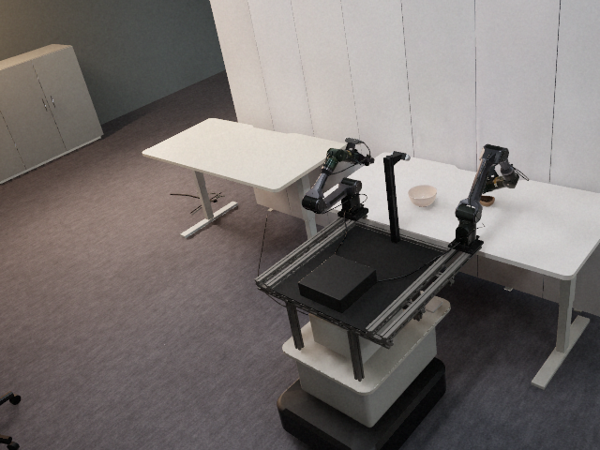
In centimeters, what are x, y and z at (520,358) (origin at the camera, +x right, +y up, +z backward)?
(113.4, -68.6, -302.2)

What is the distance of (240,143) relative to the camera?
13.585 feet

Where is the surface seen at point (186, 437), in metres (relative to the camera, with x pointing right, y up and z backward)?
(-0.568, -1.059, -2.936)

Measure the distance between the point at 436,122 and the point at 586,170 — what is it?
824 mm

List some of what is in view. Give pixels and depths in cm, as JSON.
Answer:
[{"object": "beige bowl", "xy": [422, 200], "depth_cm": 293.8}]

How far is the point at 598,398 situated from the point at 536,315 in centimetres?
62.1

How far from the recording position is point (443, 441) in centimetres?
267.6

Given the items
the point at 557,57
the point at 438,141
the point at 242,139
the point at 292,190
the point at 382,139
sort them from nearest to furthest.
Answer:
1. the point at 557,57
2. the point at 438,141
3. the point at 382,139
4. the point at 242,139
5. the point at 292,190

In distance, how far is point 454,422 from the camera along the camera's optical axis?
2.754 meters

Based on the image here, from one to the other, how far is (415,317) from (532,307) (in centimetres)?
102.2

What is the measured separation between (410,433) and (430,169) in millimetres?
1454

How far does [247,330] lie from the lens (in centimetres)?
356.2

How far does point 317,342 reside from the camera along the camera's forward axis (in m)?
2.652

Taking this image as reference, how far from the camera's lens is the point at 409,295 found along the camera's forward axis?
2.336 metres

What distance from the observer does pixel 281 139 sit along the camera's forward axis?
4.091 m

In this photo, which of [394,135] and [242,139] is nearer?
[394,135]

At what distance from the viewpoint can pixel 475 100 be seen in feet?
10.038
